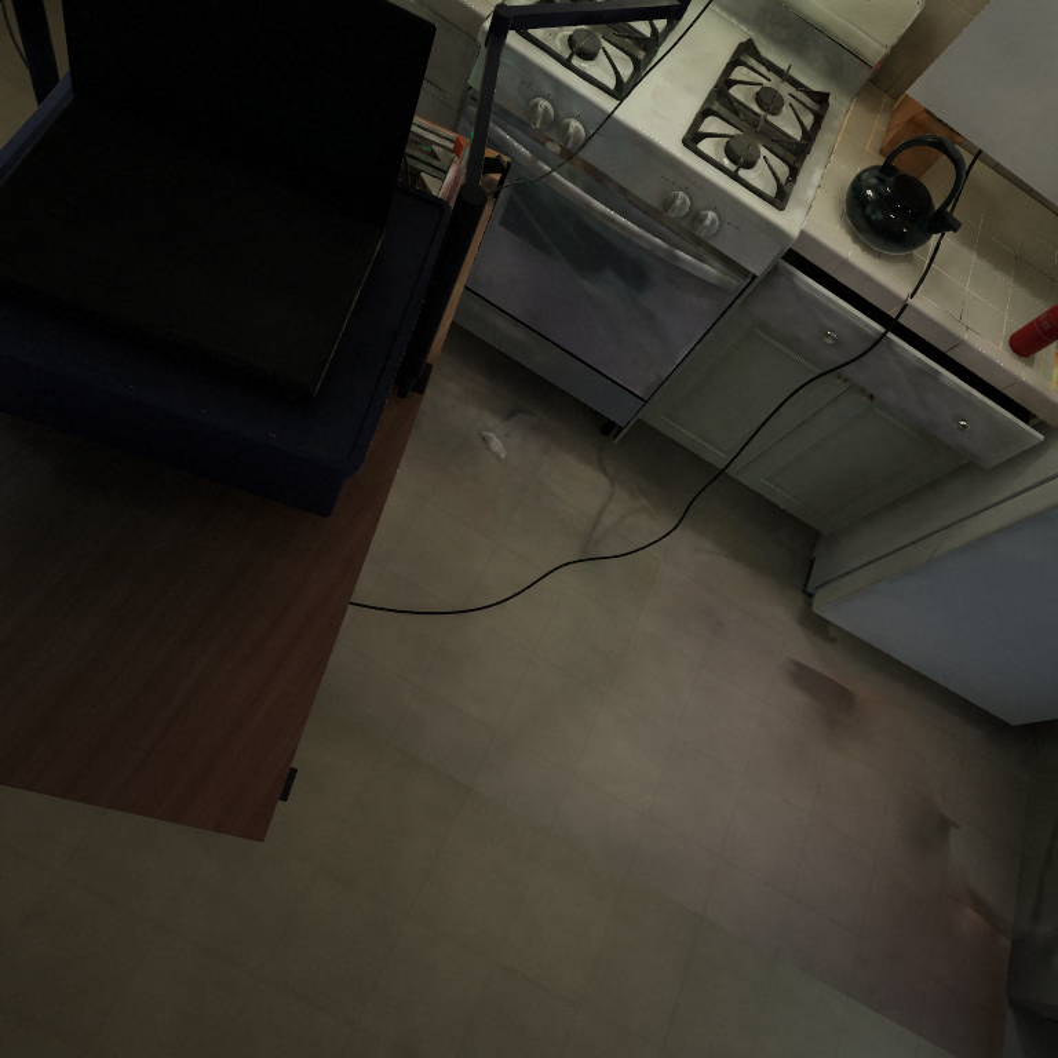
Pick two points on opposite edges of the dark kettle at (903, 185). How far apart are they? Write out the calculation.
True size ≈ 19.2 cm
Opposite edges: (888, 154), (930, 238)
Apparent size = √((930 − 888)² + (238 − 154)²) = 94 px
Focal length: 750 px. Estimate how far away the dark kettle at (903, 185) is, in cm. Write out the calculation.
Depth = focal length × true size / apparent size = 750 × 19.2 / 94 = 153.2 cm
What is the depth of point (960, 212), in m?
1.761
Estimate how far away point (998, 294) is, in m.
1.689
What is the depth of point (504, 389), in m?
2.285
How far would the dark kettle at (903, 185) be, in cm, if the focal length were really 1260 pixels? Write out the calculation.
Depth = focal length × true size / apparent size = 1260 × 19.2 / 94 = 257.4 cm
